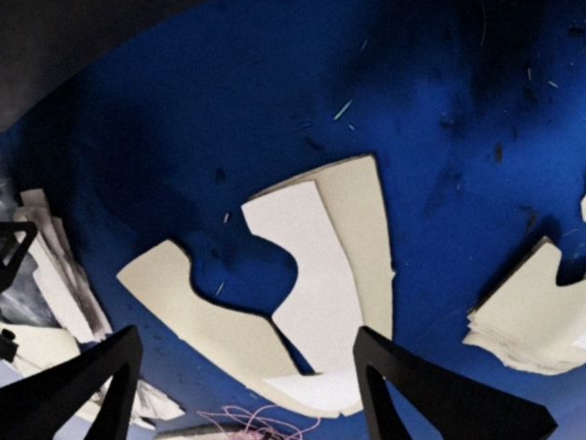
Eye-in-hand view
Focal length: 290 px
Q: Measure how far the spot at pixel (160,38) is from the gripper's fingertips.
(a) 19 cm
(b) 13 cm
(c) 43 cm
(d) 29 cm
A: (a) 19 cm
Q: Where is the greyish-beige sheet seen at (53,241) left-right relative to the gripper fingers, and how far?
(a) 21 cm left
(b) 21 cm right
A: (a) 21 cm left
Q: How far must you still advance to be level with the greyish-beige sheet seen at (53,241)?
(a) 11 cm
(b) 24 cm
(c) 16 cm
A: (c) 16 cm
Q: Determine the left-right offset of the spot at pixel (480,336) from the fingertips.
(a) 22 cm right
(b) 22 cm left
A: (a) 22 cm right
Q: sideways + vertical offset from gripper axis to the spot at pixel (88,345)
(a) 25 cm right; 24 cm down
(b) 25 cm left; 24 cm up
(c) 25 cm left; 24 cm down
(d) 25 cm right; 24 cm up
A: (c) 25 cm left; 24 cm down
Q: would 30 cm of forward travel leave the gripper short of the spot at pixel (88,345)
(a) Yes
(b) No
A: (b) No
